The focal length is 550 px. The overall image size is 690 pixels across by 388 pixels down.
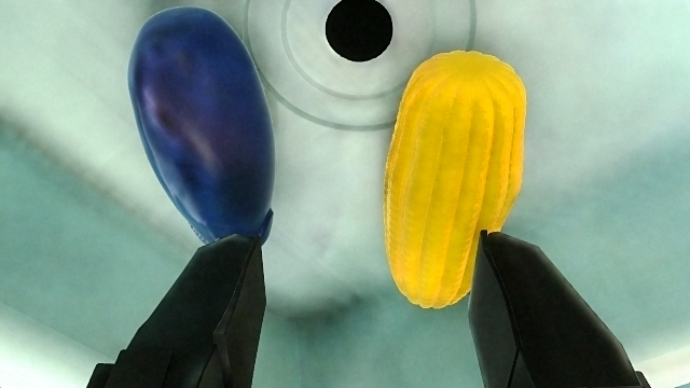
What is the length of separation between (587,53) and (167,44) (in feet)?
0.347

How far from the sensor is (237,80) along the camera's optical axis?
12.3cm

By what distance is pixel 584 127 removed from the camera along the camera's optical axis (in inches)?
6.36

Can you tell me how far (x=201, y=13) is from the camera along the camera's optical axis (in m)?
0.121

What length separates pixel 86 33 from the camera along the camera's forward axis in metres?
0.143

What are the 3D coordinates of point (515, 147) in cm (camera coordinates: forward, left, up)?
(13.3, -4.1, 1.1)

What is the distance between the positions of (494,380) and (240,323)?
0.174 ft

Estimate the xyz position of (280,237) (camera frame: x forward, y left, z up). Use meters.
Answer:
(0.193, 0.022, -0.015)

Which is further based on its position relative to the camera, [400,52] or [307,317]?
[307,317]

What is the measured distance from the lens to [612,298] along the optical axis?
0.528ft

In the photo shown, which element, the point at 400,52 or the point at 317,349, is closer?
the point at 400,52

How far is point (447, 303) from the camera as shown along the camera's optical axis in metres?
0.172

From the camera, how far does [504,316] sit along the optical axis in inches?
4.22

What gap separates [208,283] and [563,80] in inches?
4.25

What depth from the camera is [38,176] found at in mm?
164

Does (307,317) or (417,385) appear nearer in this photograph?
(417,385)
